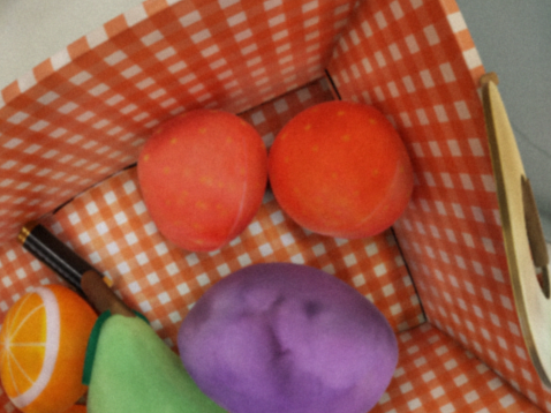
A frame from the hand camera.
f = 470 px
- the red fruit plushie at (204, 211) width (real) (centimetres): 4.8
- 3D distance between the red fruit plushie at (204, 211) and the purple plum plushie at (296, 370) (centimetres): 6.2
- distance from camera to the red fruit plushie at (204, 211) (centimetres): 15.8
